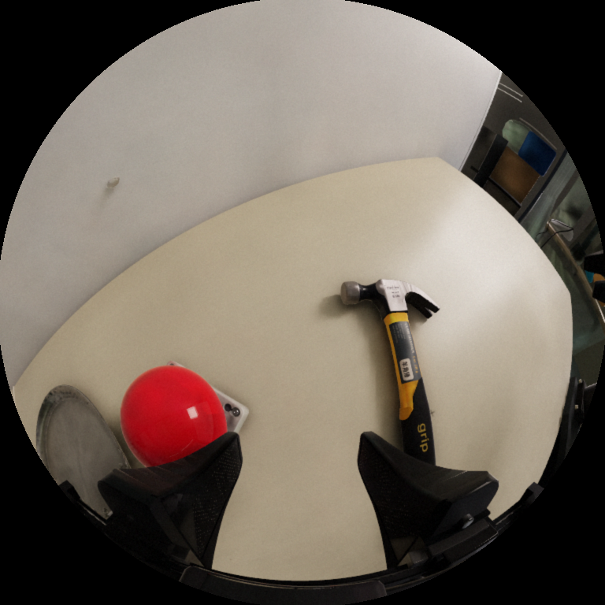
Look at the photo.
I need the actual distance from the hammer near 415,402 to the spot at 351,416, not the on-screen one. 59 millimeters
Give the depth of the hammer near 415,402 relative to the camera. 152 millimeters
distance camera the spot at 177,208 229 millimeters
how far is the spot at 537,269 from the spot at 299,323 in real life 636 millimeters
